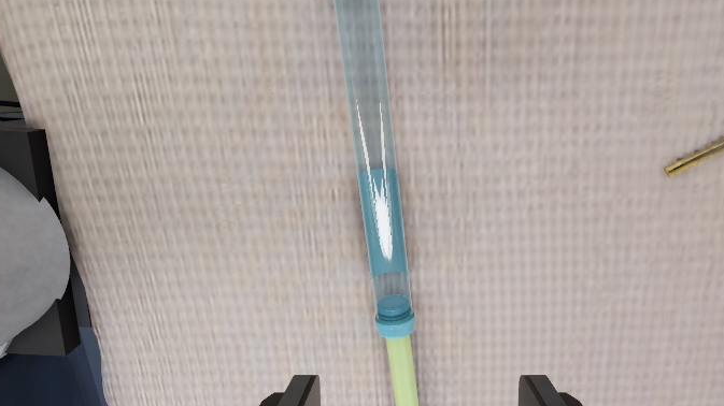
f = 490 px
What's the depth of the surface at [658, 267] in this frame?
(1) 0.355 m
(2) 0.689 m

1

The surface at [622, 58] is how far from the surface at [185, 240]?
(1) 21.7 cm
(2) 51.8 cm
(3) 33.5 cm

3

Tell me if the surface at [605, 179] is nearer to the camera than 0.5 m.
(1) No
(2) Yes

2

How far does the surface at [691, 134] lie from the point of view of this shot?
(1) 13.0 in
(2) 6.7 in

1

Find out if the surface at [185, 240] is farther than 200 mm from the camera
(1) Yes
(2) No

1

